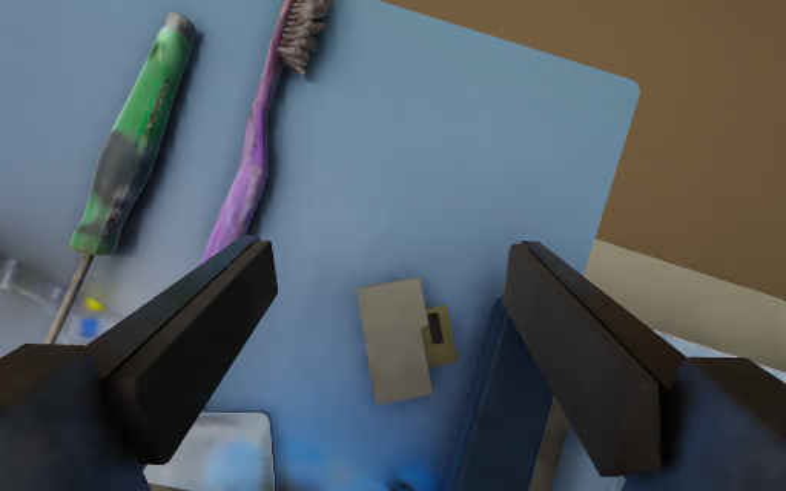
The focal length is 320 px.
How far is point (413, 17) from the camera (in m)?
0.129
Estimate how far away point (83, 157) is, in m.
0.123
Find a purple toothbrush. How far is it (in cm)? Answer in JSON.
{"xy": [300, 25], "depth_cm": 11.6}
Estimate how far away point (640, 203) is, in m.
0.124
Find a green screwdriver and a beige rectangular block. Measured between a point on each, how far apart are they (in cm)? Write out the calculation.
Green screwdriver: at (148, 95), depth ~ 11.3 cm
Beige rectangular block: at (386, 318), depth ~ 11.5 cm
Difference in the image plane ~ 11.6 cm
Depth difference = 11.5 - 11.3 = 0.2 cm
Distance = sqrt(difference in the image plane**2 + depth difference**2) = sqrt(11.6**2 + 0.2**2) = 11.6 cm
